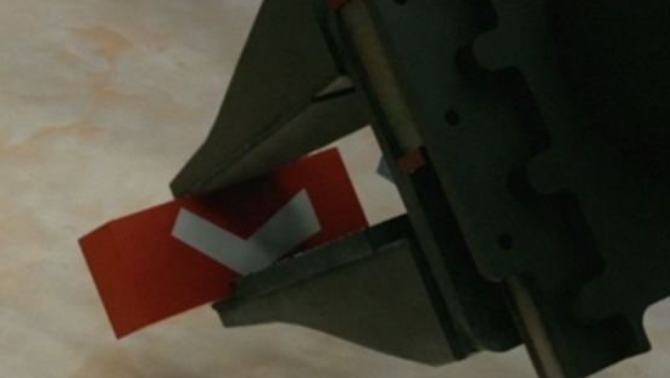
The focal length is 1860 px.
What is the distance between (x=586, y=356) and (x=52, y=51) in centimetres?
27.5

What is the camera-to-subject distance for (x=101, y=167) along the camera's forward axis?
1.544ft

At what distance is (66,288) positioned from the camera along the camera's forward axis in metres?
0.423

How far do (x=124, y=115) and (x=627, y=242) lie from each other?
9.32 inches

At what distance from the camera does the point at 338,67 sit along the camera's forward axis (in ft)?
0.968

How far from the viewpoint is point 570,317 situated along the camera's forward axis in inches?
11.02

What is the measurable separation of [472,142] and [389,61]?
0.017 meters

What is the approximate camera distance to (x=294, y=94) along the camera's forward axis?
1.012 ft

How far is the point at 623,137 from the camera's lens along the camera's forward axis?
0.283m

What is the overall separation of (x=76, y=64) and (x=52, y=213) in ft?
0.261

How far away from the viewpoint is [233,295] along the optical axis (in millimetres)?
352

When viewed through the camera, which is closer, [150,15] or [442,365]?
[442,365]

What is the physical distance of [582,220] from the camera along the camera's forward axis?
282 mm

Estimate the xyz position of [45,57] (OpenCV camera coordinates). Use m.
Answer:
(-0.081, -0.037, 0.518)

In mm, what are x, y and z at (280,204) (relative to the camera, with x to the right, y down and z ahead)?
(-11, 3, 365)

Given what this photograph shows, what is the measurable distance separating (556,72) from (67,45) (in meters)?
0.265

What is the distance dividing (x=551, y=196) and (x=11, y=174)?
8.28 inches

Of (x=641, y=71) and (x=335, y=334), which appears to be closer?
(x=641, y=71)

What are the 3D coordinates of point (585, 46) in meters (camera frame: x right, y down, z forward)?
(0.037, -0.021, 0.279)

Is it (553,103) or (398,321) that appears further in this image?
(398,321)

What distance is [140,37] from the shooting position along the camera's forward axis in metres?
0.536

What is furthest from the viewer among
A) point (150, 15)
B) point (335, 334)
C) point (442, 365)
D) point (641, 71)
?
point (150, 15)

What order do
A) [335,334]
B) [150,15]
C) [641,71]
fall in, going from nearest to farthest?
[641,71]
[335,334]
[150,15]
